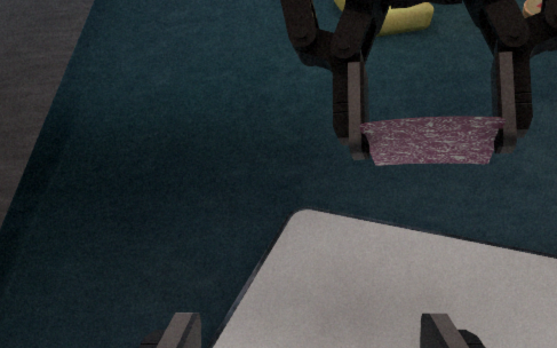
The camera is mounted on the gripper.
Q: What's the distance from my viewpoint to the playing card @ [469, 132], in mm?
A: 274 millimetres
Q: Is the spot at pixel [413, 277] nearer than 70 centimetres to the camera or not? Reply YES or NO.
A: YES
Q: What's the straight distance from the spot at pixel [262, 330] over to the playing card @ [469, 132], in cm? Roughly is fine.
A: 17 centimetres
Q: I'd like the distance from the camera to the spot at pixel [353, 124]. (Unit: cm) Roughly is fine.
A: 28 centimetres
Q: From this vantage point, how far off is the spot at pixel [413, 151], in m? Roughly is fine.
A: 0.31 metres
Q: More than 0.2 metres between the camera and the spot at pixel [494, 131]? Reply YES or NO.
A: YES
